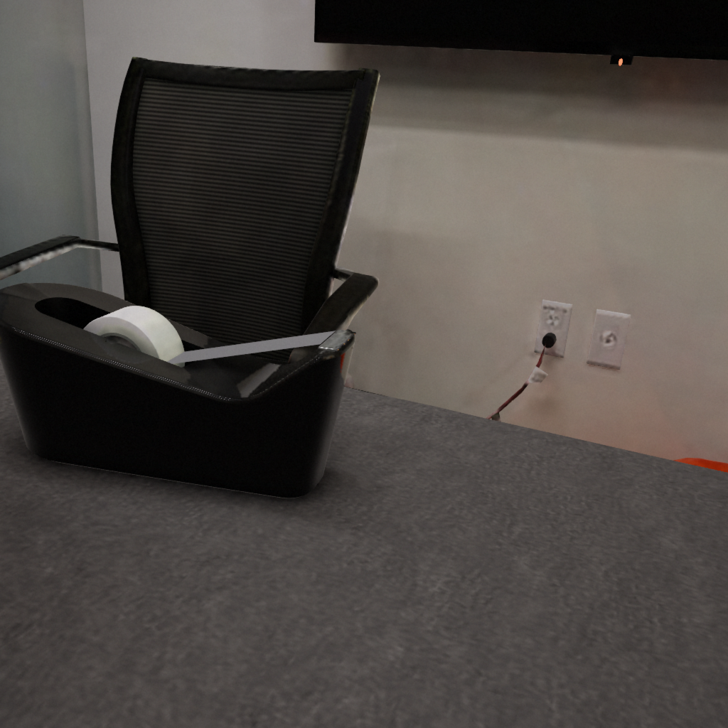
lens-to-black tape dispenser @ <229, 441> distance (millimetres): 285
lens-to-spot at pixel <222, 186> distance (millimetres): 1192
lens-to-spot at pixel <275, 126> distance (millimetres): 1159
lens-to-spot at pixel <672, 1> distance (millimetres): 1194
lens-to-spot at pixel <120, 318> distance (millimetres): 296
